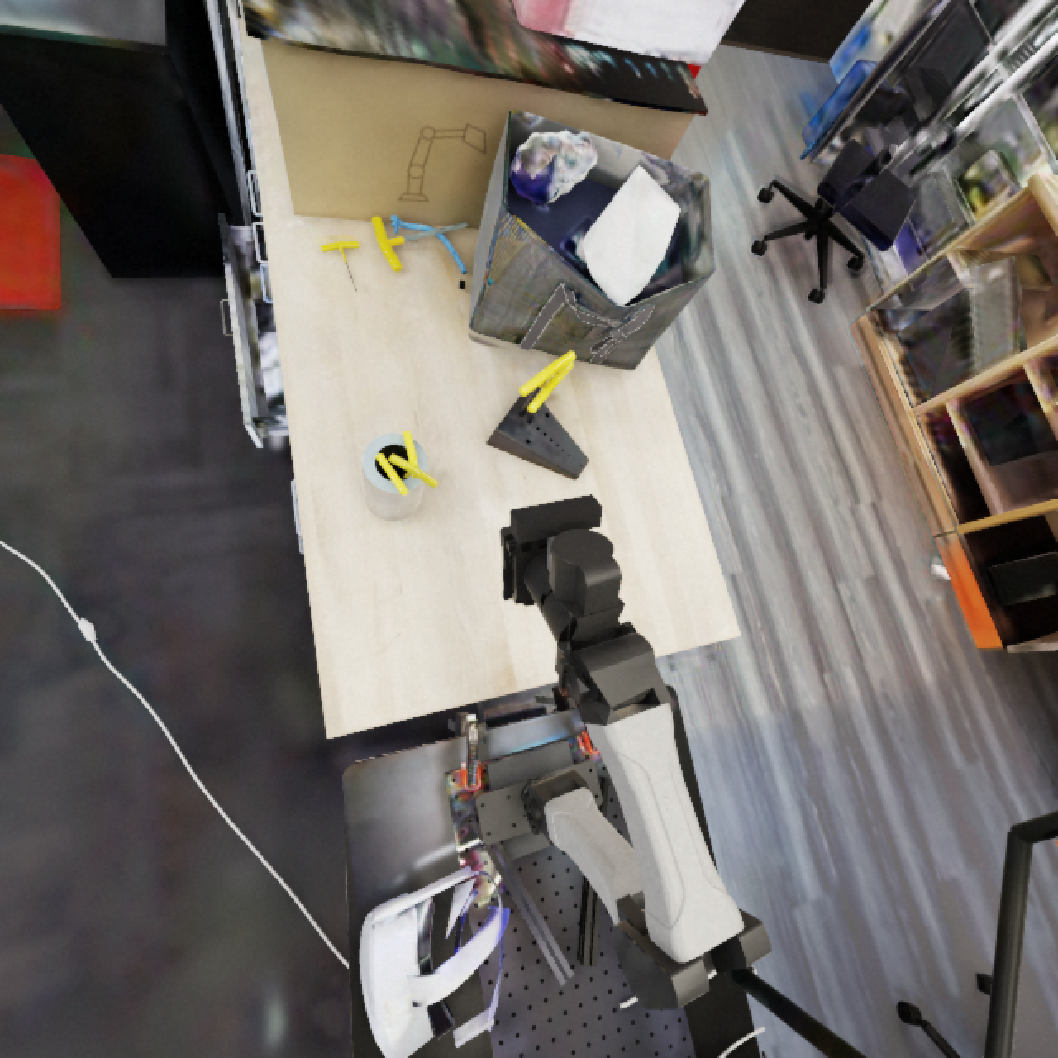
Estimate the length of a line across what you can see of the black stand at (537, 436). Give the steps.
Real size: about 19.0 cm
Edge pixels: (506, 416), (583, 467)
Size in pixels = sqrt((583 - 506)^2 + (467 - 416)^2) = 92 px
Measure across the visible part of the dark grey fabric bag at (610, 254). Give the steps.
Real size: about 41.9 cm
Edge pixels: (481, 218), (706, 282)
Size in pixels = sqrt((706 - 481)^2 + (282 - 218)^2) = 234 px
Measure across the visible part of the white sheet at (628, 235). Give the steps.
Real size: about 12.7 cm
Edge pixels: (601, 215), (660, 259)
Size in pixels = sqrt((660 - 601)^2 + (259 - 215)^2) = 74 px
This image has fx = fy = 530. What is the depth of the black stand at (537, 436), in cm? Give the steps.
Depth = focal length * real size / size in pixels = 530 * 19.0 / 92 = 109.5 cm
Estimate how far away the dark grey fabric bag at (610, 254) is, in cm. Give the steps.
Depth = focal length * real size / size in pixels = 530 * 41.9 / 234 = 94.9 cm
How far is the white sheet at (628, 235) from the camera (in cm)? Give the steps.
Depth = focal length * real size / size in pixels = 530 * 12.7 / 74 = 91.0 cm
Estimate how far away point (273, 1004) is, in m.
1.405
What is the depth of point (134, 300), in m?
1.814
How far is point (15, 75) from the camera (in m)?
1.230
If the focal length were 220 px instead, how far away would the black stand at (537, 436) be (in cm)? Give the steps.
Depth = focal length * real size / size in pixels = 220 * 19.0 / 92 = 45.4 cm
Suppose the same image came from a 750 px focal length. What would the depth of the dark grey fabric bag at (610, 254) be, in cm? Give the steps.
Depth = focal length * real size / size in pixels = 750 * 41.9 / 234 = 134.3 cm
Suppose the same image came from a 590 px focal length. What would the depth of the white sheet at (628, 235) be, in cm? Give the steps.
Depth = focal length * real size / size in pixels = 590 * 12.7 / 74 = 101.3 cm
